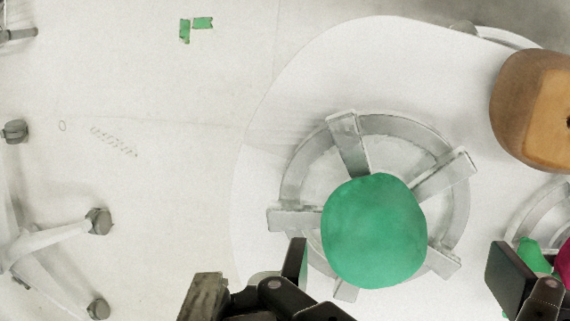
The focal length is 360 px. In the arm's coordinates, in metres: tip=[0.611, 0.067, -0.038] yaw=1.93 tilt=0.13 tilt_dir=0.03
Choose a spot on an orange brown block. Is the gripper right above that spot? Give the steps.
Orange brown block: pixel (560, 111)
Where the gripper would land: (393, 233)
Gap right in the picture: about 0.086 m
Gap up in the picture: about 0.070 m
Picture right, in the arm's axes = (cos(yaw), sin(yaw)) = (cos(1.93), sin(1.93)) = (-0.352, 0.936)
Picture up, in the arm's axes = (-sin(yaw), cos(yaw)) = (-0.936, -0.352)
Move = gap right * picture right + gap up * picture up = 0.086 * (-0.352, 0.936) + 0.070 * (-0.936, -0.352) = (-0.096, 0.056) m
Goal = tip + move = (0.611, 0.067) + (-0.096, 0.056) = (0.515, 0.123) m
Length of the move = sqrt((-0.096)^2 + 0.056^2) = 0.111 m
Lined up (within 0.02 m)? 0.111 >= 0.02, so no
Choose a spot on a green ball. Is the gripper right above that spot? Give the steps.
Green ball: pixel (357, 212)
Where the gripper would land: (393, 233)
Gap right in the picture: about -0.020 m
Gap up in the picture: about 0.011 m
Picture right, in the arm's axes = (cos(yaw), sin(yaw)) = (cos(1.93), sin(1.93)) = (-0.352, 0.936)
Picture up, in the arm's axes = (-sin(yaw), cos(yaw)) = (-0.936, -0.352)
Move = gap right * picture right + gap up * picture up = -0.020 * (-0.352, 0.936) + 0.011 * (-0.936, -0.352) = (-0.003, -0.023) m
Goal = tip + move = (0.611, 0.067) + (-0.003, -0.023) = (0.608, 0.044) m
Length of the move = sqrt((-0.003)^2 + (-0.023)^2) = 0.023 m
Lined up (within 0.02 m)? 0.023 >= 0.02, so no
